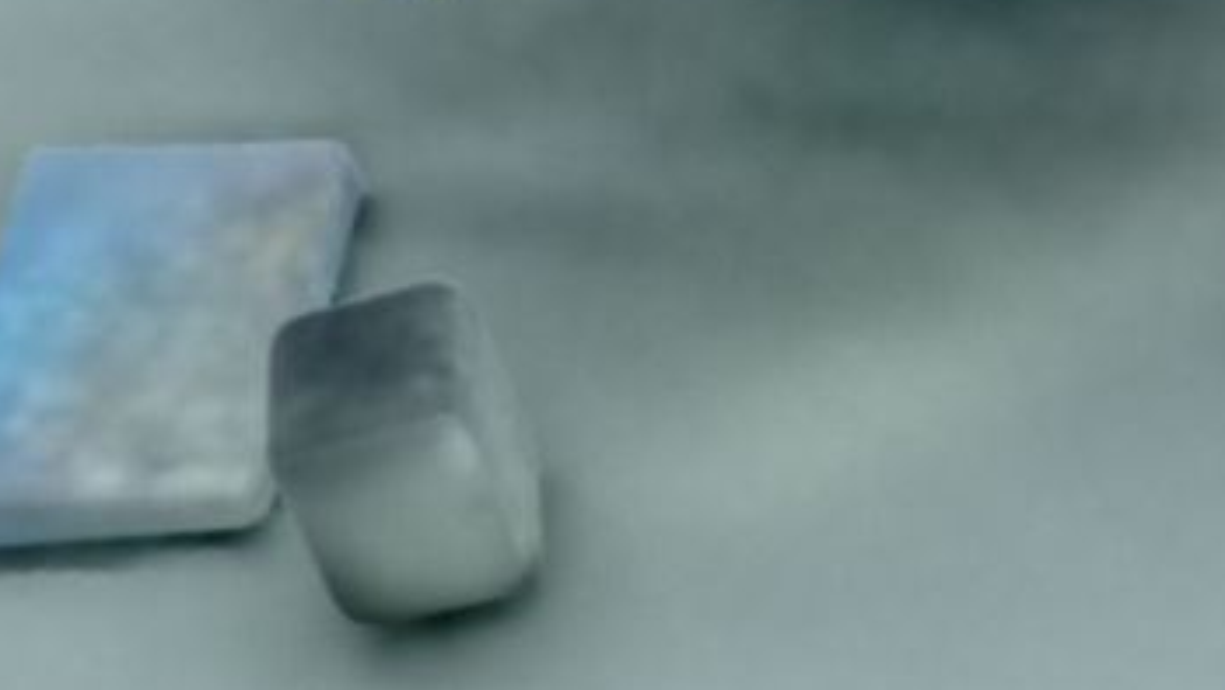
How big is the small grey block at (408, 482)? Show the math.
Actual size ~ 7.3 cm
Endpoints: (359, 298), (443, 609)
Apparent size = sqrt((443 - 359)**2 + (609 - 298)**2) = 322 px
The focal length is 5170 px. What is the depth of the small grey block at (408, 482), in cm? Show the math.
Distance = focal length * actual size / apparent size = 5170 * 7.3 / 322 = 117.2 cm
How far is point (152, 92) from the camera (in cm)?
134.1
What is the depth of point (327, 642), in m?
1.182
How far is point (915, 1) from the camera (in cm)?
129.0
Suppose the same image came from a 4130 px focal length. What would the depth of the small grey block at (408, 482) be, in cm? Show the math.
Distance = focal length * actual size / apparent size = 4130 * 7.3 / 322 = 93.6 cm
